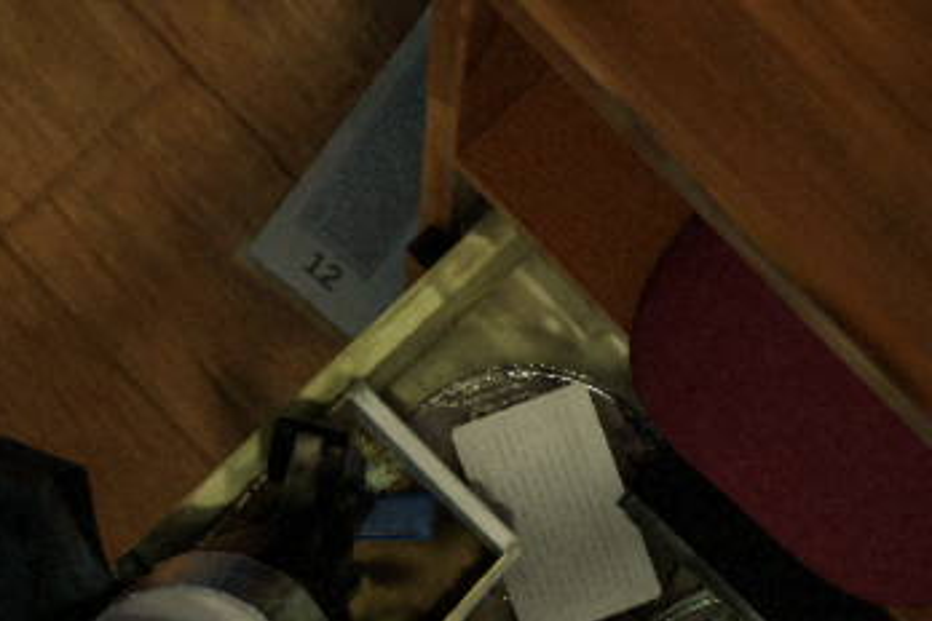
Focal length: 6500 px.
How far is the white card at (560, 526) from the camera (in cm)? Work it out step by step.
True span ≈ 8.6 cm
Edge pixels: (516, 404), (595, 620)
Span in pixels = √((595 - 516)² + (620 - 404)²) = 230 px
Distance from the camera = focal length × true span / span in pixels = 6500 × 8.6 / 230 = 243.0 cm
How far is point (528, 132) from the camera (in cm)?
231.2
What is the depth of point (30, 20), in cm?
346.3
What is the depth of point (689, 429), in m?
2.273
